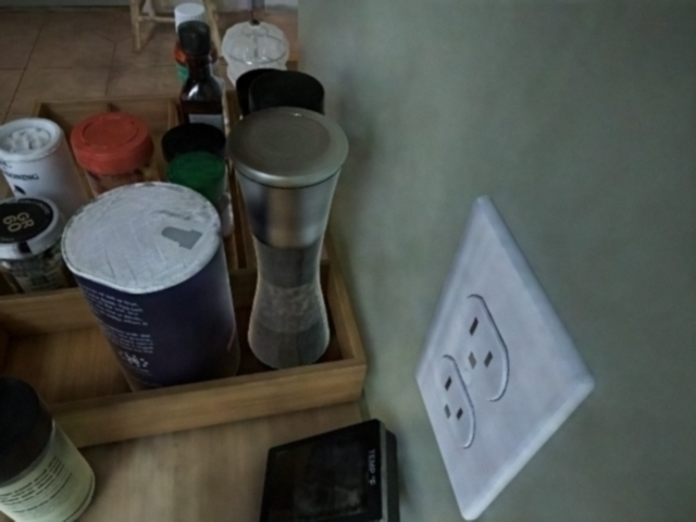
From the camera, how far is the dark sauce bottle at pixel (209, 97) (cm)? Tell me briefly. Approximately 46.6 cm.
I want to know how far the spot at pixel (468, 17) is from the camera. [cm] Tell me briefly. The depth is 16.9 cm.
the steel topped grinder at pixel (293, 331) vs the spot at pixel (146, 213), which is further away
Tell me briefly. The farther one is the steel topped grinder at pixel (293, 331).
